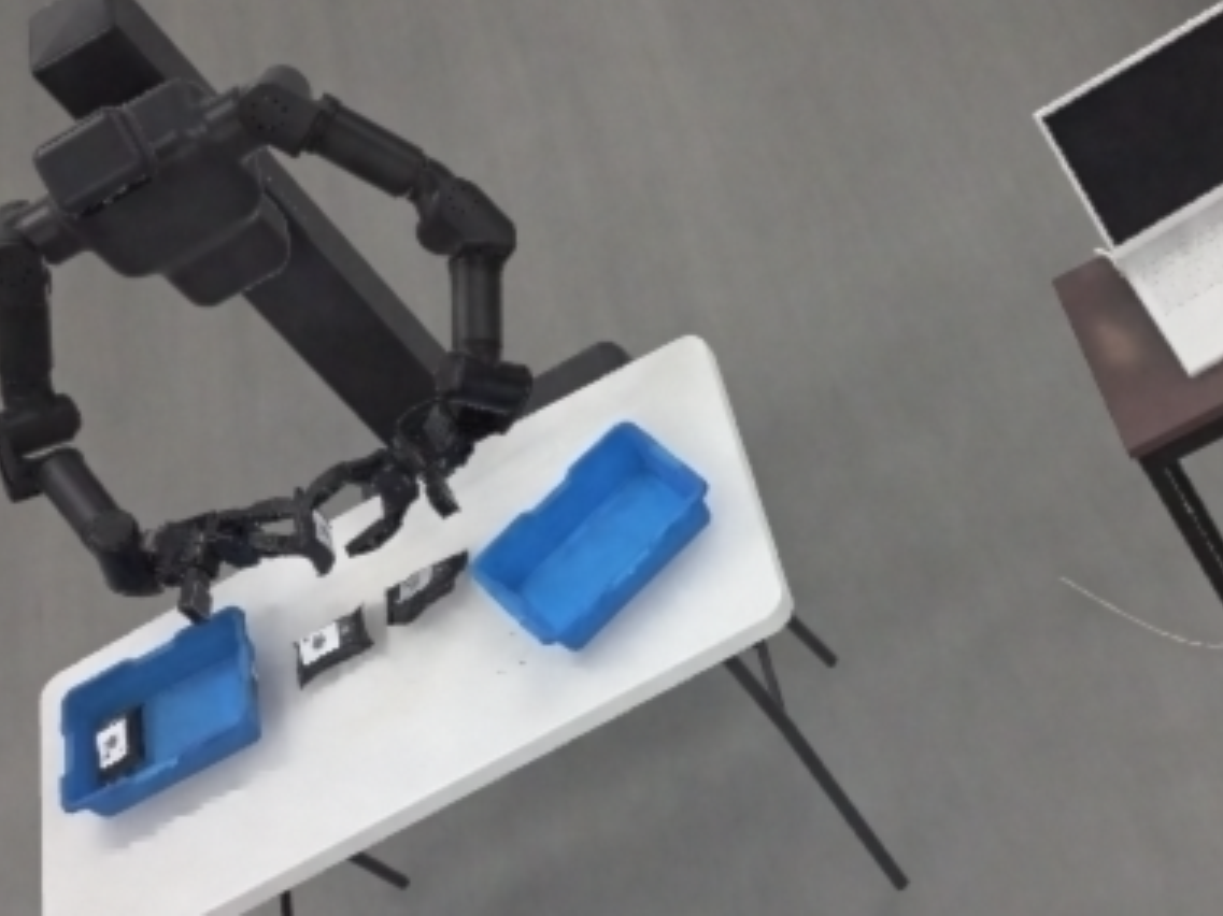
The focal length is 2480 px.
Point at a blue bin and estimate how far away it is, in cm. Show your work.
Location: (595, 530)
Endpoints: (513, 617), (678, 458)
Size in the image = √((678 − 513)² + (617 − 458)²) = 229 px
Real size ≈ 32.1 cm
Distance from the camera = focal length × real size ÷ size in the image = 2480 × 32.1 ÷ 229 = 347.6 cm
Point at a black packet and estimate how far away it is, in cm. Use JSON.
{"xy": [127, 740], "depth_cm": 368.5}
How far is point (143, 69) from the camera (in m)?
3.67
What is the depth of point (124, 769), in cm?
367.0
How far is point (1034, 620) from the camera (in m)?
4.17
